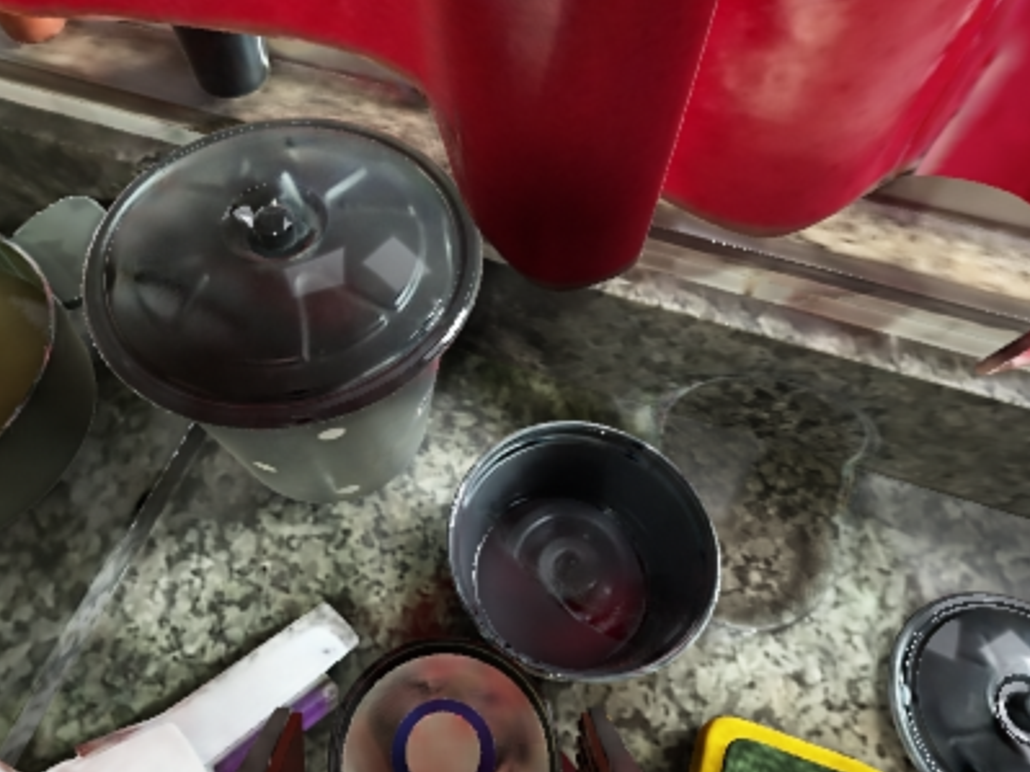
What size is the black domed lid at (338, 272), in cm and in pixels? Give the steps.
Real span ≈ 18.5 cm
Edge pixels: (83, 272), (482, 272)
Apparent span = 482 − 83 = 399 px
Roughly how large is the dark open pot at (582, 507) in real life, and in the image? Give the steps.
Real span ≈ 13.8 cm
Edge pixels: (446, 552), (719, 552)
Apparent span = 719 − 446 = 273 px
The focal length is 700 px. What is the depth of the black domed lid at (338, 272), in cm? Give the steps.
Distance = focal length × real span ÷ apparent span = 700 × 18.5 ÷ 399 = 32.5 cm
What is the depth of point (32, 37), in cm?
42.4
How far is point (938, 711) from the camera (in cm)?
37.2
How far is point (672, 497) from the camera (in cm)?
37.4
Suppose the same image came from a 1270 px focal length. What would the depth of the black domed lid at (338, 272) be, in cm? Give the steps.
Distance = focal length × real span ÷ apparent span = 1270 × 18.5 ÷ 399 = 58.9 cm
